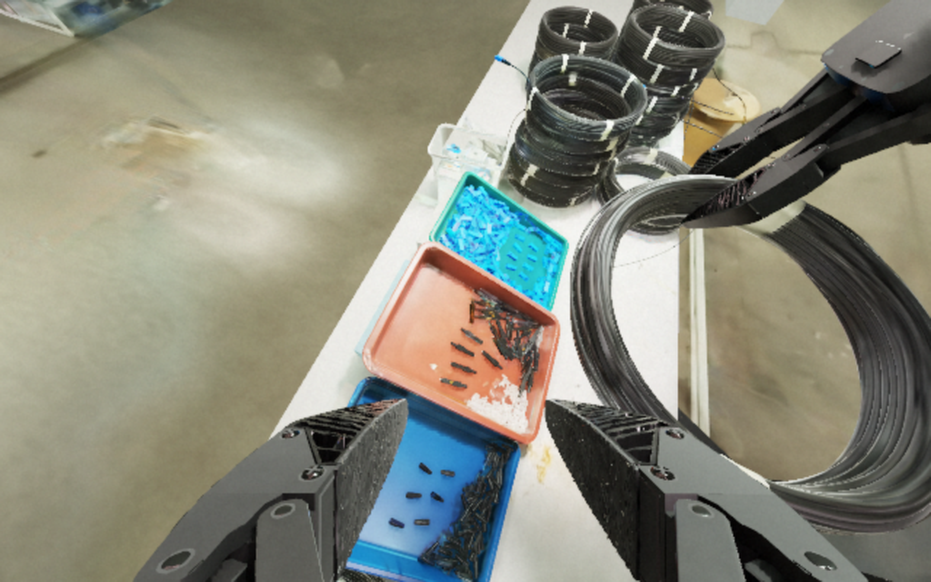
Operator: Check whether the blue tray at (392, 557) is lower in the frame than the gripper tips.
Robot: Yes.
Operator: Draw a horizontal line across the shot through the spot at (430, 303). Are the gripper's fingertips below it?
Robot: Yes.
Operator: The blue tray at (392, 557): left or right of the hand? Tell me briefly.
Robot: Going by the photo, left.
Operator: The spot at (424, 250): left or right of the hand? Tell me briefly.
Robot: Going by the photo, left.
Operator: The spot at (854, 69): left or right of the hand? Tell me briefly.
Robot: Going by the photo, right.
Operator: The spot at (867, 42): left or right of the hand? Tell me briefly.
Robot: Going by the photo, right.
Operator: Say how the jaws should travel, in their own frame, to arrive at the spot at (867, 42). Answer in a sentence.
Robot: The gripper should go 26.6 cm right, 22.3 cm up and 5.4 cm forward.
